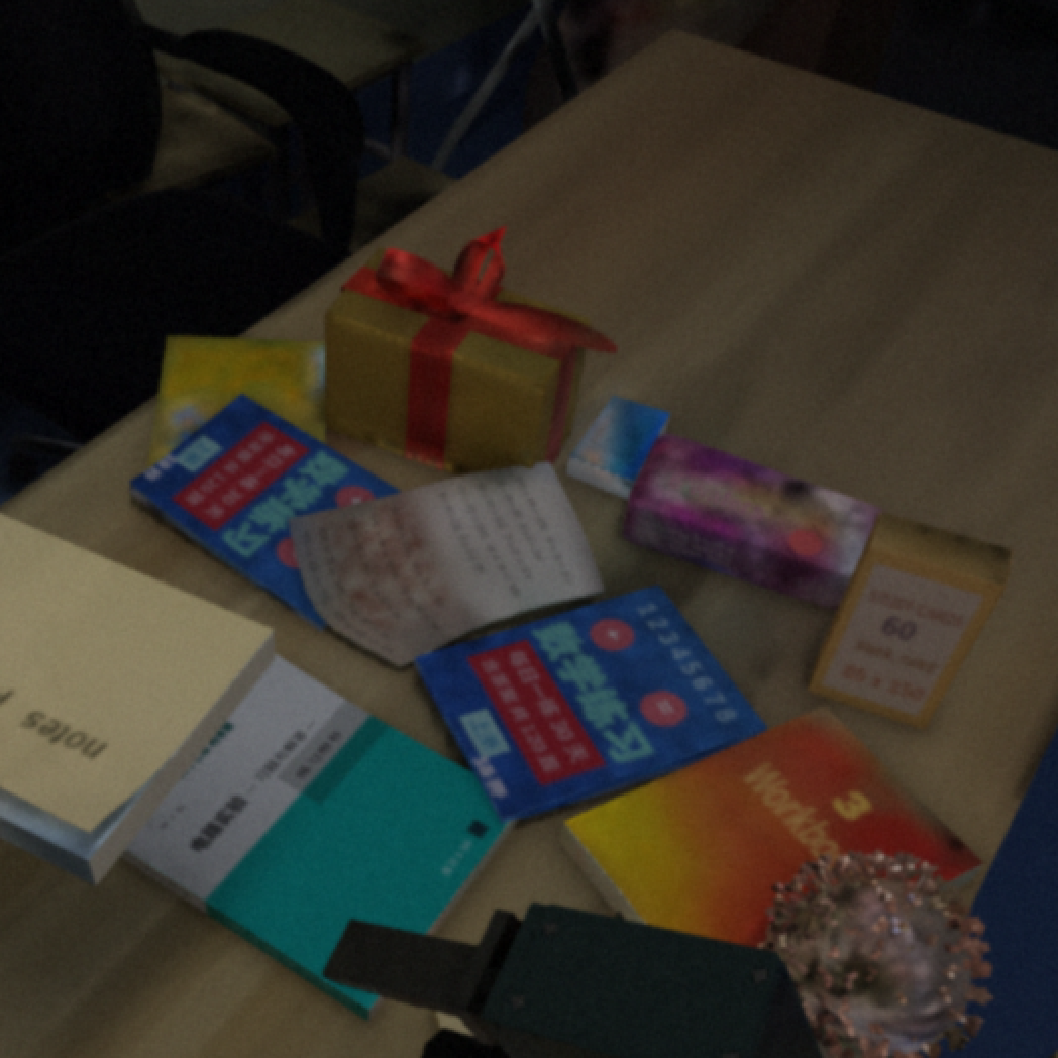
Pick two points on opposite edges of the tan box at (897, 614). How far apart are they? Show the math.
Real size ~ 9.3 cm
Endpoints: (844, 592), (971, 646)
Size in pixels = sqrt((971 - 844)**2 + (646 - 592)**2) = 138 px
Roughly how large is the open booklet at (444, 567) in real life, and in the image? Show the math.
Real size ~ 23.0 cm
Endpoints: (311, 600), (583, 533)
Size in pixels = sqrt((583 - 311)**2 + (600 - 533)**2) = 280 px
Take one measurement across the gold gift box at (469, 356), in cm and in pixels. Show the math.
Real size ~ 22.9 cm
Endpoints: (341, 287), (575, 413)
Size in pixels = sqrt((575 - 341)**2 + (413 - 287)**2) = 266 px
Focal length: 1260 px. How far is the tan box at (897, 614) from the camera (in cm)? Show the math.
Depth = focal length * real size / size in pixels = 1260 * 9.3 / 138 = 84.9 cm
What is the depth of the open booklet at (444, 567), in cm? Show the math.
Depth = focal length * real size / size in pixels = 1260 * 23.0 / 280 = 103.5 cm
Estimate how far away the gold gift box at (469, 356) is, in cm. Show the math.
Depth = focal length * real size / size in pixels = 1260 * 22.9 / 266 = 108.5 cm
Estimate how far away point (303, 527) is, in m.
1.03
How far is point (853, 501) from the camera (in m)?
1.03
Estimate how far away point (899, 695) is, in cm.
93.8
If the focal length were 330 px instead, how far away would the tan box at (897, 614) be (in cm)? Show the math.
Depth = focal length * real size / size in pixels = 330 * 9.3 / 138 = 22.2 cm
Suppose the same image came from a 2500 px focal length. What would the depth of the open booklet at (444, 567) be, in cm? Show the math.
Depth = focal length * real size / size in pixels = 2500 * 23.0 / 280 = 205.4 cm
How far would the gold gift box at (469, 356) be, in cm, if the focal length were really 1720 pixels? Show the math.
Depth = focal length * real size / size in pixels = 1720 * 22.9 / 266 = 148.1 cm
